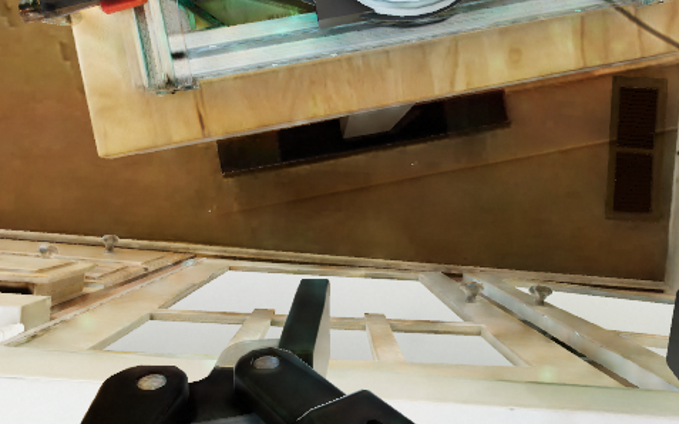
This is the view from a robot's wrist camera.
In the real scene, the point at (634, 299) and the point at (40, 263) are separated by 108.5 centimeters, point to point.
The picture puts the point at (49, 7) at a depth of 53.7 centimeters.
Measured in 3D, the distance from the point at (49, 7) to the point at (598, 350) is 60.4 centimeters.
